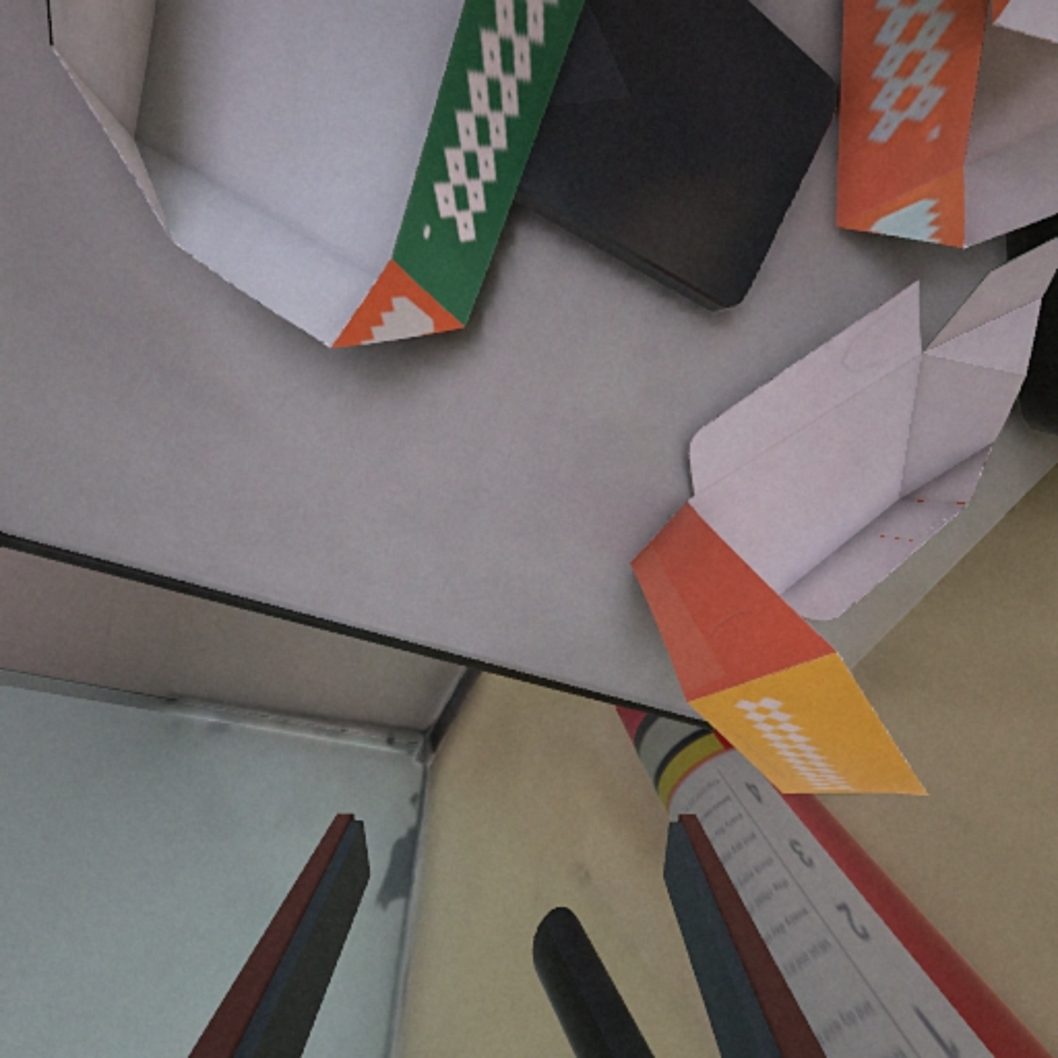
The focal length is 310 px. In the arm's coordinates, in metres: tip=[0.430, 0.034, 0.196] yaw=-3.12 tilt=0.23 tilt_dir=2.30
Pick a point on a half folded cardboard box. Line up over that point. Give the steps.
Half folded cardboard box: pixel (734, 561)
Spot straight below the gripper: (498, 606)
Error right in the picture ≈ 0.084 m
Error up in the picture ≈ 0.057 m
Picture right, in the arm's axes = (cos(yaw), sin(yaw)) = (cos(-3.12), sin(-3.12)) = (-1.000, -0.022)
Picture up, in the arm's axes = (-sin(yaw), cos(yaw)) = (0.022, -1.000)
Move = error right · picture right + error up · picture up = 0.084 · (-1.000, -0.022) + 0.057 · (0.022, -1.000) = (-0.083, -0.059) m
Goal = tip + move = (0.430, 0.034) + (-0.083, -0.059) = (0.347, -0.025) m
Distance to move = √((-0.083)² + (-0.059)²) = 0.102 m
Lined up before the move (within 0.02 m)? 0.102 ≥ 0.02, so no
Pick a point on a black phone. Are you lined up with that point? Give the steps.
Black phone: pixel (627, 139)
Spot straight below the gripper: (498, 606)
Error right in the picture ≈ 0.051 m
Error up in the picture ≈ 0.195 m
Picture right, in the arm's axes = (cos(yaw), sin(yaw)) = (cos(-3.12), sin(-3.12)) = (-1.000, -0.022)
Picture up, in the arm's axes = (-sin(yaw), cos(yaw)) = (0.022, -1.000)
Move = error right · picture right + error up · picture up = 0.051 · (-1.000, -0.022) + 0.195 · (0.022, -1.000) = (-0.047, -0.196) m
Goal = tip + move = (0.430, 0.034) + (-0.047, -0.196) = (0.383, -0.162) m
Distance to move = √((-0.047)² + (-0.196)²) = 0.202 m
Lined up (within 0.02 m)? 0.202 ≥ 0.02, so no
